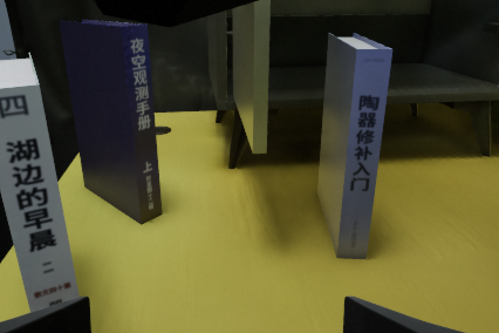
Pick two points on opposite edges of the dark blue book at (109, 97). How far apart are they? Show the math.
Physical size: about 26.8 cm
Endpoints: (103, 21), (118, 208)
Size in the image = sqrt((118 - 103)^2 + (208 - 21)^2) = 188 px
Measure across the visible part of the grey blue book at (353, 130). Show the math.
Physical size: about 27.0 cm
Endpoints: (345, 259), (360, 36)
Size in the image = sqrt((360 - 345)^2 + (259 - 36)^2) = 224 px
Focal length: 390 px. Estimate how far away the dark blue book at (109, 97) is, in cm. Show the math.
Depth = focal length * physical size / size in the image = 390 * 26.8 / 188 = 55.6 cm
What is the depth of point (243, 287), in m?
0.421
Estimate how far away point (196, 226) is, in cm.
53.2
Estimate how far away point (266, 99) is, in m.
0.397
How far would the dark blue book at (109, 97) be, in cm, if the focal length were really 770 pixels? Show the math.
Depth = focal length * physical size / size in the image = 770 * 26.8 / 188 = 109.8 cm
